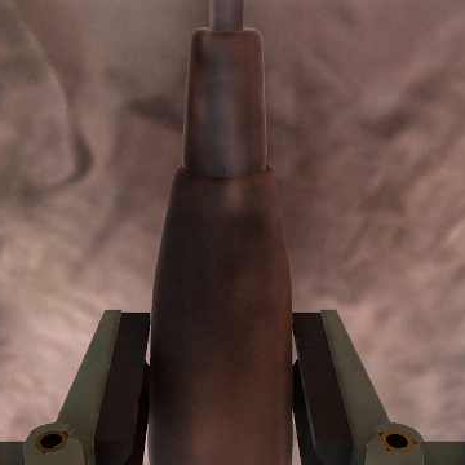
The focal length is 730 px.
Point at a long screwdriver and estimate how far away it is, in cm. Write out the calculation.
Pixel: (222, 404)
Edge pixels: (163, 232), (284, 232)
Size in pixels = 284 - 163 = 121 px
Physical size ≈ 2.8 cm
Depth = focal length · physical size / size in pixels = 730 · 2.8 / 121 = 16.9 cm
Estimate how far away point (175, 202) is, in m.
0.163
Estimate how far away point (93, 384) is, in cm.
16.0
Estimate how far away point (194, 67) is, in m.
0.154
